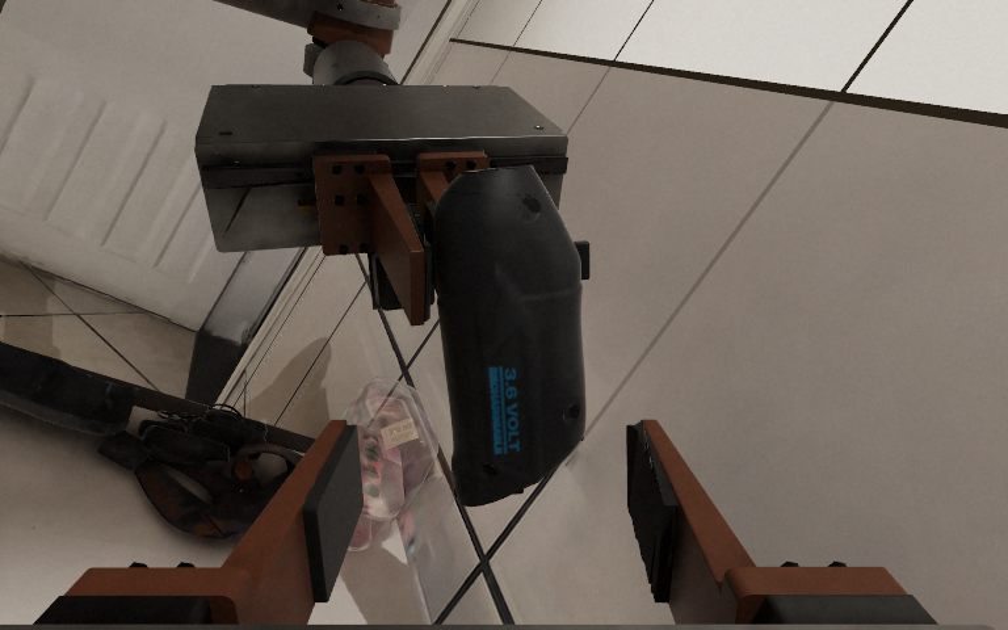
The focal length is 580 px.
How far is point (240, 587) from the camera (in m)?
0.093
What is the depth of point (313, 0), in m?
0.367
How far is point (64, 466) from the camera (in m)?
0.312
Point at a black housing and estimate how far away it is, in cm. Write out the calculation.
Pixel: (537, 272)
Edge pixels: (506, 166), (526, 488)
Size in the image = √((526 - 506)² + (488 - 166)²) = 323 px
Real size ≈ 10.1 cm
Distance = focal length × real size / size in the image = 580 × 10.1 / 323 = 18.1 cm
